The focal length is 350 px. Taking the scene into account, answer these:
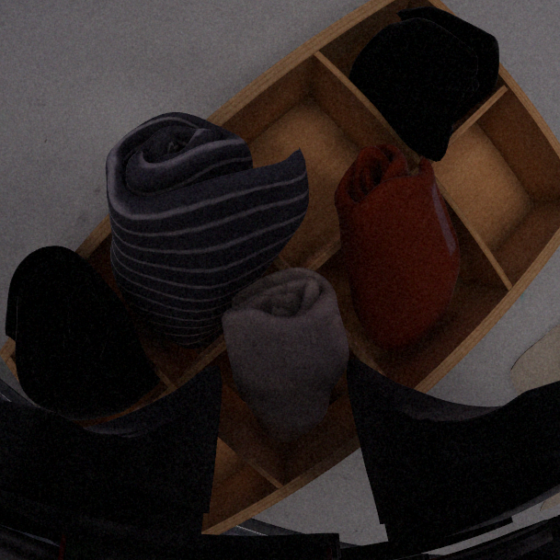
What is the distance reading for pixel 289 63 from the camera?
13.0 centimetres

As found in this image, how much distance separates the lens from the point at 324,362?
0.416ft

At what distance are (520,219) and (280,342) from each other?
0.571 ft

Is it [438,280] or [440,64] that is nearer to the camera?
[440,64]

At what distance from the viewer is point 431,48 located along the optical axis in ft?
0.35

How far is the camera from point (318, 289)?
5.05 inches

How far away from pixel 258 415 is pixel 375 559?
4.14 inches

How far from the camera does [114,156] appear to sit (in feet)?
0.32

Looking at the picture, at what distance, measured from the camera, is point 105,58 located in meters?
0.18

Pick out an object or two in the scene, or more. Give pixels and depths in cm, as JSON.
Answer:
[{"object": "striped rolled cloth", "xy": [174, 276], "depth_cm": 11.7}, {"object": "rust-red rolled cloth", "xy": [380, 231], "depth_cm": 10.7}, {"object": "pale rolled cloth", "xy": [304, 352], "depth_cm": 12.3}, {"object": "black rolled cloth", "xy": [61, 350], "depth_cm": 12.7}]

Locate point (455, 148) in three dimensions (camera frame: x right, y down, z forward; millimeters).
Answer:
(105, -77, 177)

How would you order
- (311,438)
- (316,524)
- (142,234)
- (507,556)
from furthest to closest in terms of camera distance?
(316,524) → (311,438) → (142,234) → (507,556)

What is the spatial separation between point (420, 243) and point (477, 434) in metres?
0.08

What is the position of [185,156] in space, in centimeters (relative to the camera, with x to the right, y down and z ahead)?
(-2.8, -3.6, 9.5)

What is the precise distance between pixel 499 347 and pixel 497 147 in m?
0.13

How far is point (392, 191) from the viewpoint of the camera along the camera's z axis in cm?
10.2

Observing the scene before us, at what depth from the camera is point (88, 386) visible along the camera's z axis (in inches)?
4.43
